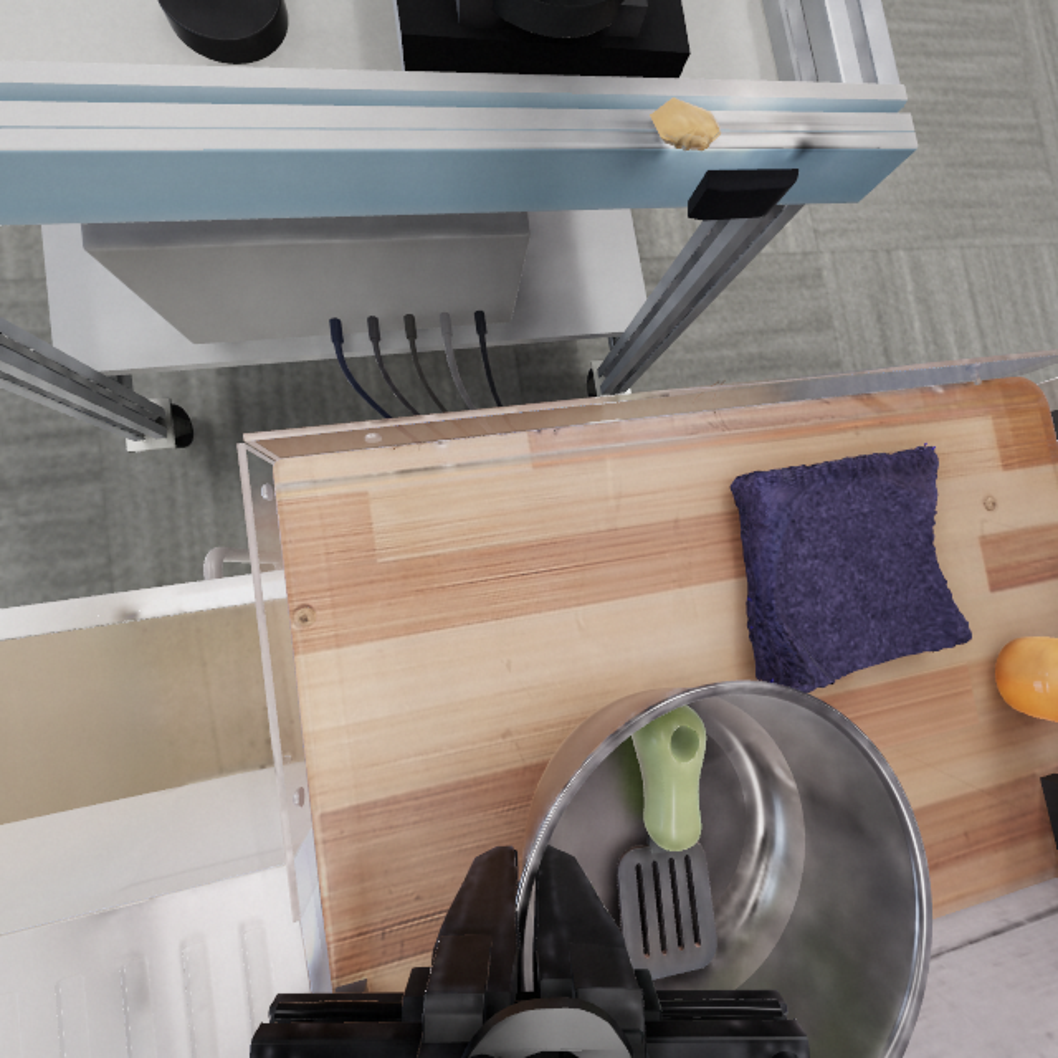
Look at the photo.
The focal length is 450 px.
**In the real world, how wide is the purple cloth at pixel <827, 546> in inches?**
3.6 inches

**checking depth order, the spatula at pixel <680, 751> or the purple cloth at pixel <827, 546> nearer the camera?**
the spatula

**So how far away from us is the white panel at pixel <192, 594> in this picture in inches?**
9.6 inches

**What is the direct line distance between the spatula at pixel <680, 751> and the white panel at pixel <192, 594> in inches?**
9.9 inches

